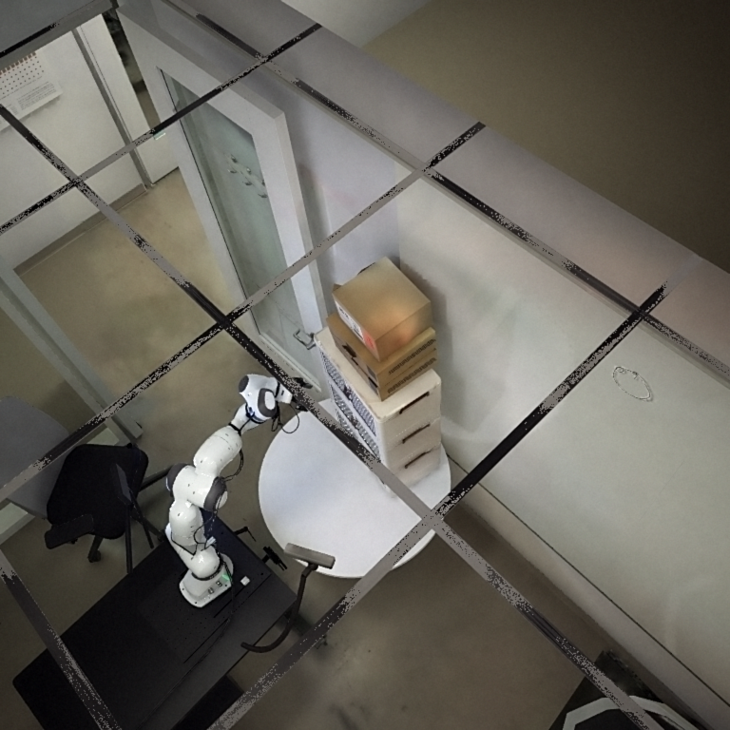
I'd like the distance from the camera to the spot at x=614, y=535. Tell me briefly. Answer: Looks like 2.72m.
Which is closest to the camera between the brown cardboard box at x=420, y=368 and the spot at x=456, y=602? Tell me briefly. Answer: I'd say the brown cardboard box at x=420, y=368.
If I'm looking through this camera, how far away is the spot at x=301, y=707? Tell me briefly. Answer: Approximately 3.59m.
